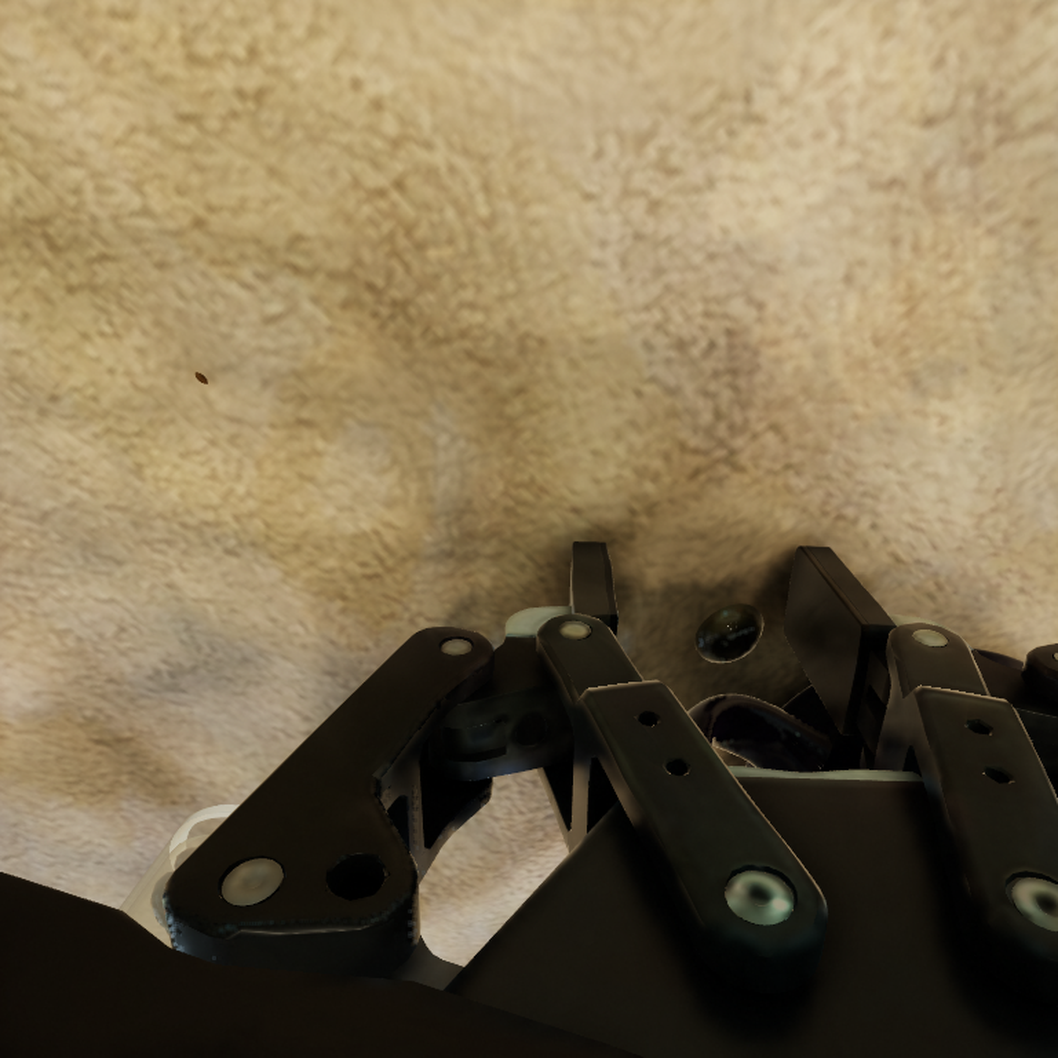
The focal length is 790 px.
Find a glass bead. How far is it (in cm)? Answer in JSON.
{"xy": [714, 641], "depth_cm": 17.2}
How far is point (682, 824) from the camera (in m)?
0.078
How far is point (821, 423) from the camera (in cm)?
14.9
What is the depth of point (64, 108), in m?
0.124
